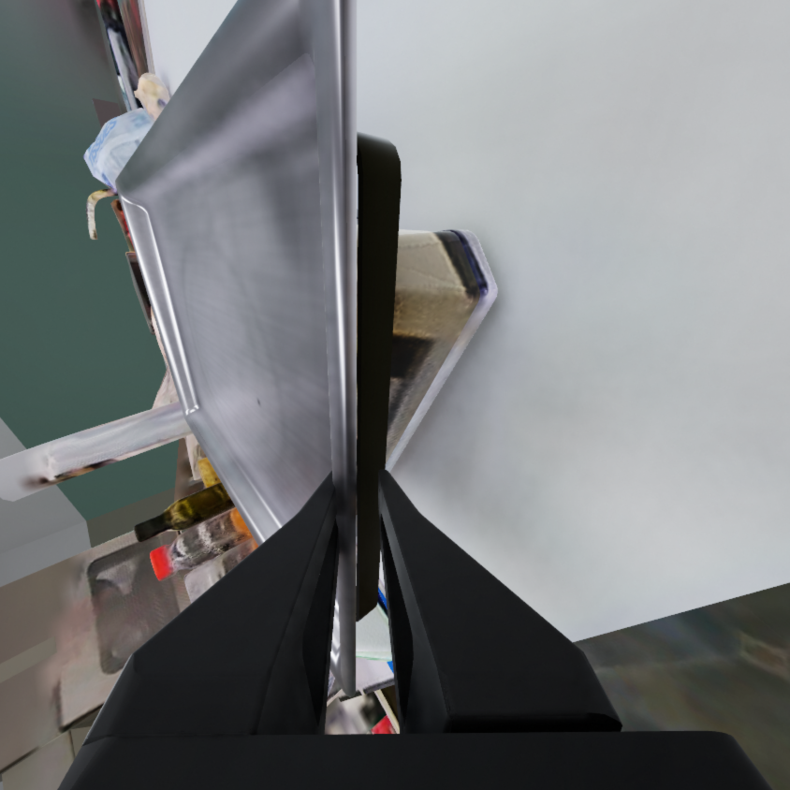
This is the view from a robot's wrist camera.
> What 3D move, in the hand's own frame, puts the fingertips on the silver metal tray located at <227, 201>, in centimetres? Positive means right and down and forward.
-5.7, -9.1, 7.8
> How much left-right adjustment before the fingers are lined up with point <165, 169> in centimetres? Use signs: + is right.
-9.7
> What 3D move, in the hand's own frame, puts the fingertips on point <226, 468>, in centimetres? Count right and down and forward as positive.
-12.1, 10.8, 13.8
